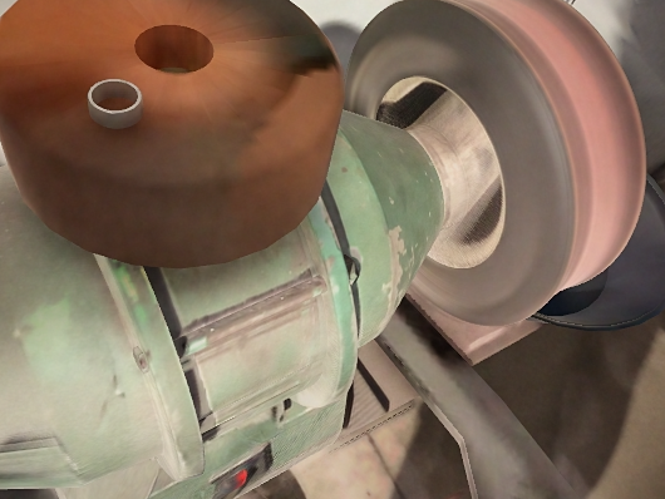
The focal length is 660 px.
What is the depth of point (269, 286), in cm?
20.8
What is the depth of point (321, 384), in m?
0.250
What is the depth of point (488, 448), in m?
0.380
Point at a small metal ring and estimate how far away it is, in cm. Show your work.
Position in the image: (108, 117)
Endpoints: (87, 106), (142, 101)
Span in the image = sqrt((142 - 87)^2 + (106 - 101)^2) = 55 px
Real span: about 1.2 cm
Distance = focal length * real span / span in the image = 660 * 1.2 / 55 = 14.4 cm
